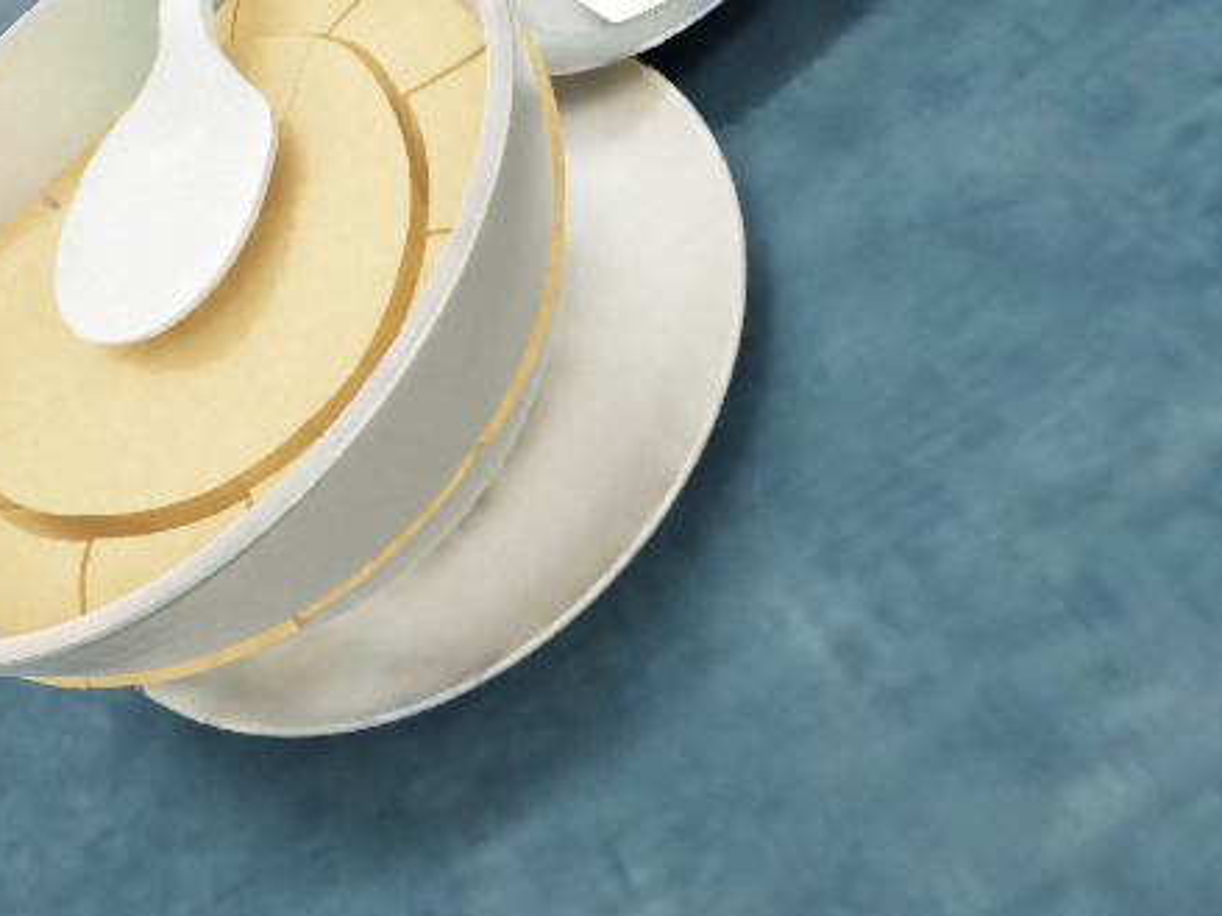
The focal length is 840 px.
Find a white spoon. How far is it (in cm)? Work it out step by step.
Pixel: (148, 182)
Endpoints: (103, 344), (230, 62)
Size in pixels = √((230 - 103)² + (344 - 62)²) = 309 px
Real size ≈ 4.5 cm
Depth = focal length · real size / size in pixels = 840 · 4.5 / 309 = 12.2 cm
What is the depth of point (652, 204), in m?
0.143
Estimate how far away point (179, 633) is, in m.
0.088
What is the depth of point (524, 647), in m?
0.115
